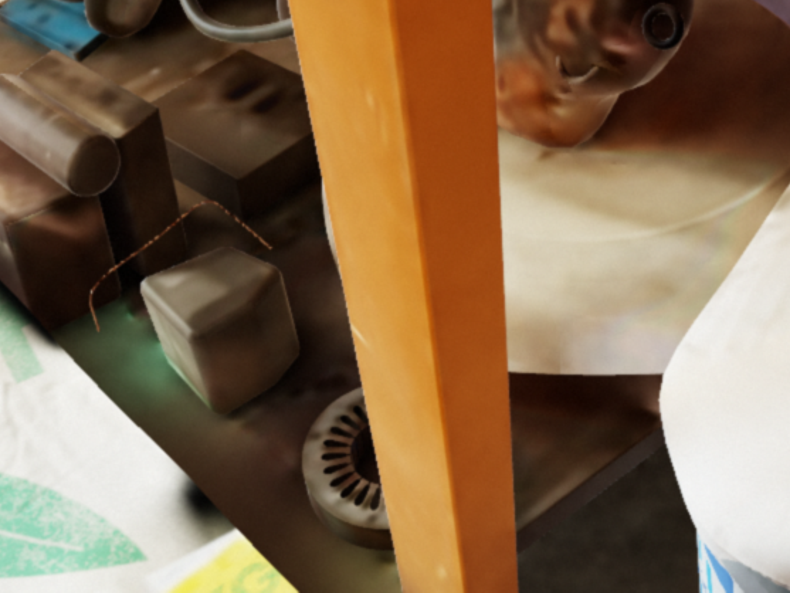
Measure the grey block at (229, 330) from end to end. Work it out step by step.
Real size ≈ 9.2 cm
Edges: (199, 255), (255, 395)
Apparent size = √((255 - 199)² + (395 - 255)²) = 151 px
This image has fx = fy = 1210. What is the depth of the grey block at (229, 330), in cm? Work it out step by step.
Distance from the camera = focal length · real size / apparent size = 1210 · 9.2 / 151 = 73.7 cm
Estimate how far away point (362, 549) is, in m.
0.663
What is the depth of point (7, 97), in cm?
75.8
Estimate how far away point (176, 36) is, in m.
1.030
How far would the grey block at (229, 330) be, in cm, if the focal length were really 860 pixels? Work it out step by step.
Distance from the camera = focal length · real size / apparent size = 860 · 9.2 / 151 = 52.4 cm
